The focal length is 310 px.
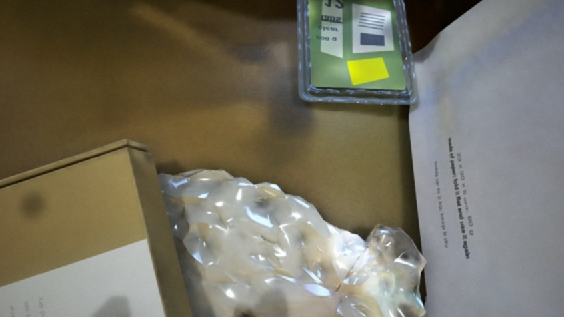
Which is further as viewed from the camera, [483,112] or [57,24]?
[57,24]

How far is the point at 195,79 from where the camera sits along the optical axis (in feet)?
0.733

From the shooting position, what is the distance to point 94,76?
220 millimetres

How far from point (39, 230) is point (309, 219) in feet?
0.450

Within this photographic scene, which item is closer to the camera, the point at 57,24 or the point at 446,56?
the point at 446,56

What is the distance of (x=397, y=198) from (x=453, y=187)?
0.139ft

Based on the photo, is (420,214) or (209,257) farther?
(420,214)

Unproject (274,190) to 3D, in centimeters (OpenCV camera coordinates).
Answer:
(-0.4, 2.0, 19.0)

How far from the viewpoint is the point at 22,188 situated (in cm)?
15.7

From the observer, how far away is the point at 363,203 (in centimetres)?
21.1

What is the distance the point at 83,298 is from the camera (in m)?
0.148

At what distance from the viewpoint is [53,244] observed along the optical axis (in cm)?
15.2

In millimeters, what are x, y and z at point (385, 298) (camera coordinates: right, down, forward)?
(58, 79, 176)

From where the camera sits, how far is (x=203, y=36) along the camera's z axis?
0.790 feet

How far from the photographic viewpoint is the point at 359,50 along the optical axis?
0.743 feet

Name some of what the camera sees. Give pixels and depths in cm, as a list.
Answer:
- green blister pack (335, 48): 22.6 cm

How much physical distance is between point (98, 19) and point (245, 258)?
0.218 metres

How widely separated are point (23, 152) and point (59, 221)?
3.33 inches
